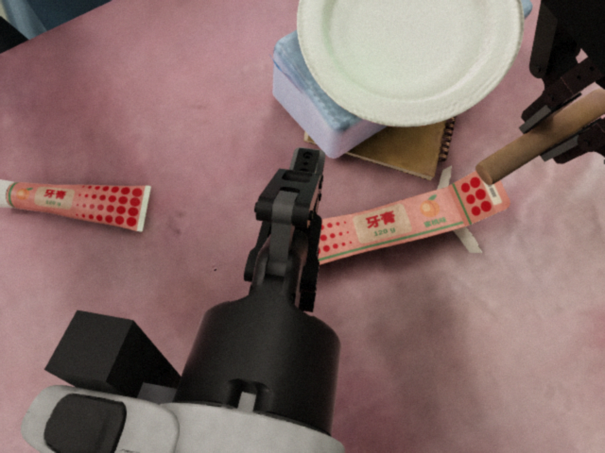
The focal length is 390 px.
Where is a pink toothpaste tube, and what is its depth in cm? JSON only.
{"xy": [99, 204], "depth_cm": 41.3}
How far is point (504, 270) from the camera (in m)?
0.396
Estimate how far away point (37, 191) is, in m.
0.410
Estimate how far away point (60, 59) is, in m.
0.459
